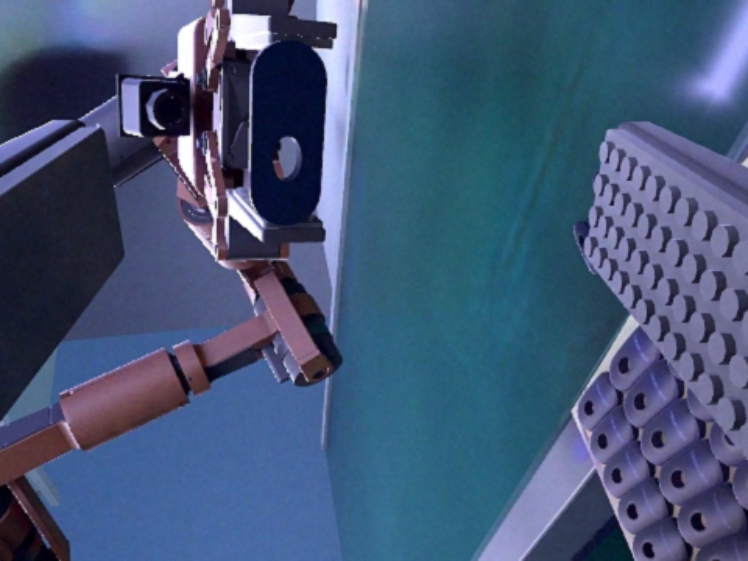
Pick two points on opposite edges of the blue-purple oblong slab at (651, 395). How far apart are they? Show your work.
Real size: about 2.2 cm
Edge pixels: (638, 378), (663, 409)
Size in the image = sqrt((663 - 638)^2 + (409 - 378)^2) = 40 px
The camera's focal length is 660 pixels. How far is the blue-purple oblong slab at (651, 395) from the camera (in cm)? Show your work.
Depth = focal length * real size / size in the image = 660 * 2.2 / 40 = 36.3 cm
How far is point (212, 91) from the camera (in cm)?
29.7
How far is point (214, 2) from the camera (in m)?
0.264
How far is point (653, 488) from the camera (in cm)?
37.3
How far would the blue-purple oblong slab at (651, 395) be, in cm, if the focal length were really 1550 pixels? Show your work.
Depth = focal length * real size / size in the image = 1550 * 2.2 / 40 = 85.3 cm
